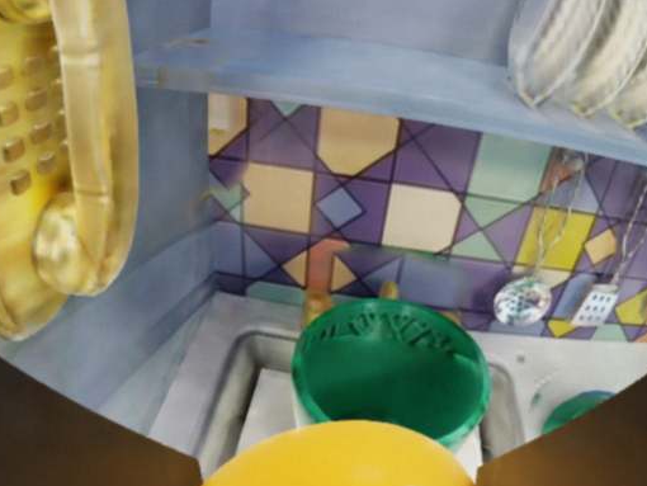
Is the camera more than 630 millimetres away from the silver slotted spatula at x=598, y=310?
No
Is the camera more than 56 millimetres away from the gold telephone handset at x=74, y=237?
Yes
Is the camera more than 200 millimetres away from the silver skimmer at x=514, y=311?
Yes
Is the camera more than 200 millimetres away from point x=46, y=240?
No
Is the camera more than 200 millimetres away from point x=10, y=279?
No
